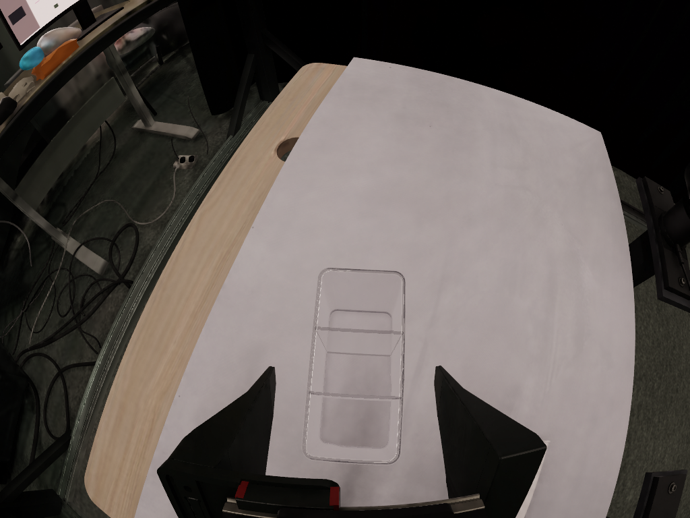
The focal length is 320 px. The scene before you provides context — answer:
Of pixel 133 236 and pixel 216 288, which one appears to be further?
pixel 133 236

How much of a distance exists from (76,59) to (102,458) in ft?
2.762

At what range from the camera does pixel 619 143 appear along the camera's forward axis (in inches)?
40.63

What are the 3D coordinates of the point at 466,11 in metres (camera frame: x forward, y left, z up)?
(0.851, -0.444, 0.901)

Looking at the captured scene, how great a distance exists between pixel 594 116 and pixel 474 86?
1094 millimetres

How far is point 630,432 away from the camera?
68.6 centimetres

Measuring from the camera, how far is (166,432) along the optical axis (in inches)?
9.87

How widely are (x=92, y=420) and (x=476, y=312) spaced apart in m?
1.225

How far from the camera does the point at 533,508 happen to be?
0.673 ft

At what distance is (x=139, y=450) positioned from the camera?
0.256 metres

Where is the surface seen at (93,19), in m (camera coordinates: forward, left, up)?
(0.644, 0.905, 0.859)

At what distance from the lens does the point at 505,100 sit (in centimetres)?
45.0

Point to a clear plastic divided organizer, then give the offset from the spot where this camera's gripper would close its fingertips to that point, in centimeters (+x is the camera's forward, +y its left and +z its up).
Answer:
(339, 415), offset (1.1, 0.9, -2.2)

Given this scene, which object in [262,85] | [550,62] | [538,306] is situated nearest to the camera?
[538,306]

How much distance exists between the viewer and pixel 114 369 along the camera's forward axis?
0.856 metres

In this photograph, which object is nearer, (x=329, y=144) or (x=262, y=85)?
(x=329, y=144)

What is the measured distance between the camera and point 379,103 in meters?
0.440

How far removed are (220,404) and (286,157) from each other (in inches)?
43.54
